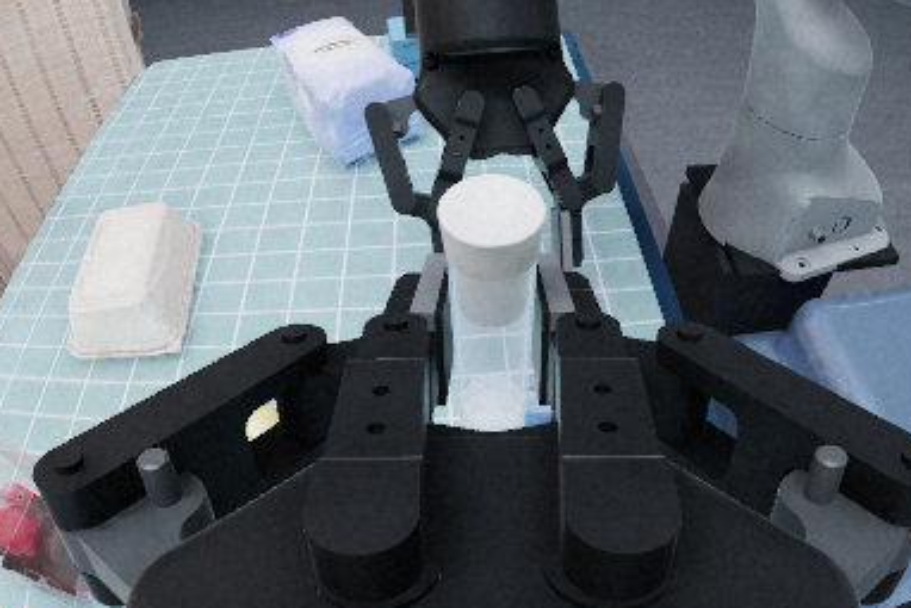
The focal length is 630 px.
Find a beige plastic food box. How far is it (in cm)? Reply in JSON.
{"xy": [141, 249], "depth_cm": 53.0}
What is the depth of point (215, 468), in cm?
8.7
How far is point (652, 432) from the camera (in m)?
0.074
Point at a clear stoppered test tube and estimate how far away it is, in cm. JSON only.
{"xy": [492, 387], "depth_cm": 14.6}
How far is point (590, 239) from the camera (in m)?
0.611
